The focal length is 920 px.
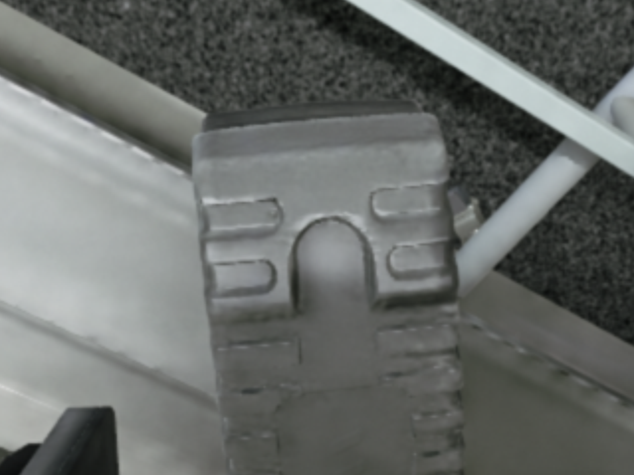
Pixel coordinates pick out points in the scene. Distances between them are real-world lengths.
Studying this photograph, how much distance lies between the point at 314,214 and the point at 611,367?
0.974 metres

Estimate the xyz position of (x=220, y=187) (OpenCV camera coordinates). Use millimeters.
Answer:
(-20, -11, 196)

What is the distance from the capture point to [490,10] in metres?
0.904

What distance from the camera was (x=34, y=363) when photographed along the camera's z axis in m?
0.268

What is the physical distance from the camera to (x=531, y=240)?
3.521ft

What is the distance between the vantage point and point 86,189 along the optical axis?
25.1 centimetres

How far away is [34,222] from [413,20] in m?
0.485

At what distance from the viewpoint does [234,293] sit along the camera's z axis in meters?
0.194

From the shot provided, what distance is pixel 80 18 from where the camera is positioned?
0.933 metres

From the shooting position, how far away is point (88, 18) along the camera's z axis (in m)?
0.933

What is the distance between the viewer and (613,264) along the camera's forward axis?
108.9cm

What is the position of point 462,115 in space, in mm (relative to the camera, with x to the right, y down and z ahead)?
(158, -133, 978)

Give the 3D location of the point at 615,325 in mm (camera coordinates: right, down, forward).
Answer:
(372, 107, 1145)

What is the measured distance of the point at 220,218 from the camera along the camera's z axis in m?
0.196

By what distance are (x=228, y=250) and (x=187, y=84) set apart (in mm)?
805
